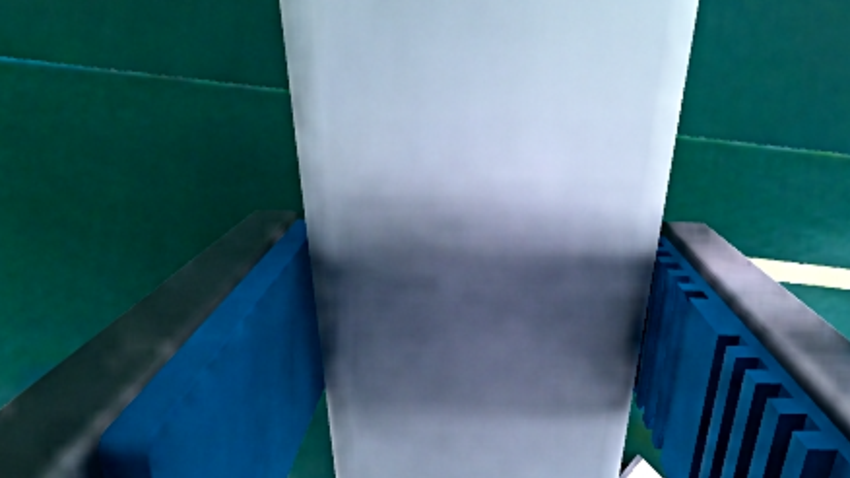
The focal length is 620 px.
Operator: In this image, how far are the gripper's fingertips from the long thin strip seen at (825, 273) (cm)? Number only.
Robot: 14.4
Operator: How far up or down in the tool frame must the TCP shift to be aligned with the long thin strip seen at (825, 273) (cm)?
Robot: 3.4 down
